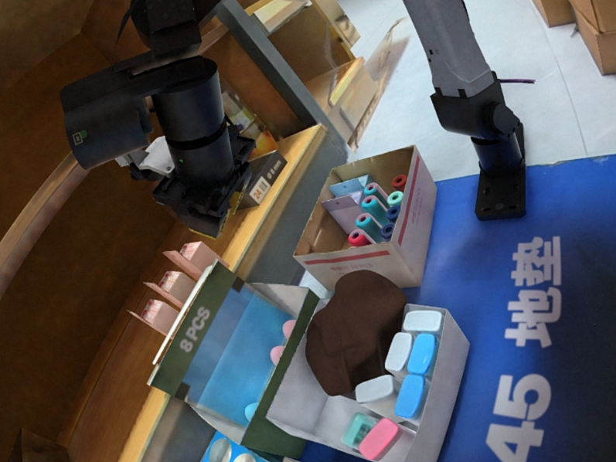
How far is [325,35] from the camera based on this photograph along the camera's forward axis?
0.807 meters

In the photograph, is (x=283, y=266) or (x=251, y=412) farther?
(x=283, y=266)

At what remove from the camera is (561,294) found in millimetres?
276

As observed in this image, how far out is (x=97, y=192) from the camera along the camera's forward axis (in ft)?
2.228

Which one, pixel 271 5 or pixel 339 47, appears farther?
pixel 339 47

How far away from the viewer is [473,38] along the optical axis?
0.305 m

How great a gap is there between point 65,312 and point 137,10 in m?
0.664

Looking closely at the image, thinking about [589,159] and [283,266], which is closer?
[589,159]

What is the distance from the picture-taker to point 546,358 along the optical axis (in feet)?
0.815

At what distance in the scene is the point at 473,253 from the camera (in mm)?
383

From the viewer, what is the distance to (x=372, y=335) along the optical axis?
0.938 ft

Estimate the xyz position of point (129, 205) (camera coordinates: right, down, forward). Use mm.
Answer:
(-427, -64, 736)

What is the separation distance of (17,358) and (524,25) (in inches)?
58.21

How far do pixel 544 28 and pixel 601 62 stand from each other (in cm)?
32.1

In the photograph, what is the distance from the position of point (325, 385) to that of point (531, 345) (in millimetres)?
209

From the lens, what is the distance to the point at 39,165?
22.68 inches

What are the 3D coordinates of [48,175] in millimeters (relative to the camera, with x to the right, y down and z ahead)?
(-574, -125, 592)

